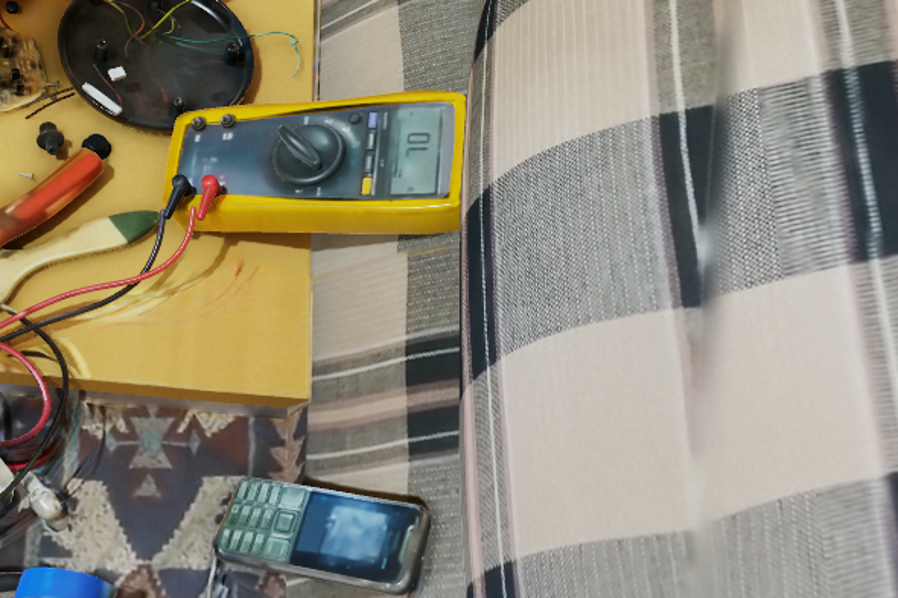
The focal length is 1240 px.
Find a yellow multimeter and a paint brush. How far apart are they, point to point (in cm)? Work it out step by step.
Yellow multimeter: pixel (396, 152), depth ≈ 73.2 cm
Paint brush: pixel (14, 265), depth ≈ 70.3 cm
Gap across the image ≈ 22.4 cm
Depth gap = 73.2 - 70.3 = 2.9 cm
Straight-line distance = sqrt(gap across the image^2 + depth gap^2) = sqrt(22.4^2 + 2.9^2) = 22.6 cm
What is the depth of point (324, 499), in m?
0.68
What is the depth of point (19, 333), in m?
0.69
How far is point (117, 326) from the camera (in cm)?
71.7
